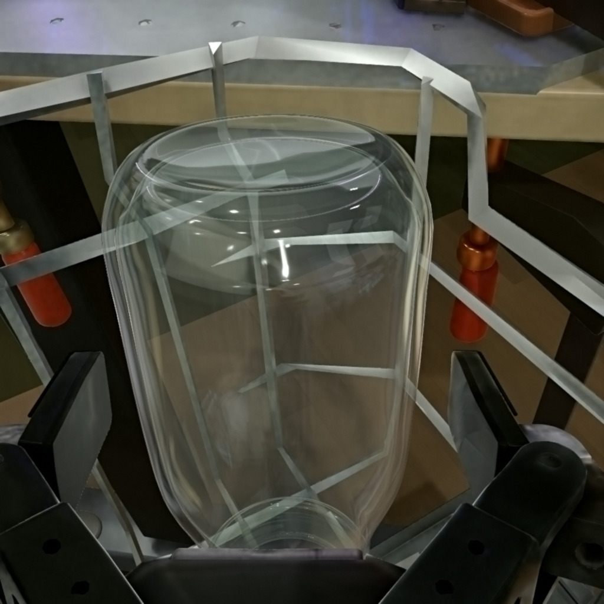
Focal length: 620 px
**Question:** How much farther from the camera is the clamp at (50, 294) than the clear glass container at (311, 214) in centimeters?
**Answer:** 25.5 cm

**Question:** I'd like the distance from the camera to point (399, 585). In centimeters, please.
**Answer:** 8.2 cm

**Question:** Let me know whether point (445, 515) is farther from the camera than 100 cm.
**Answer:** nope

**Question:** Point (449, 228) closer than 72 cm to the lens?
**Answer:** nope

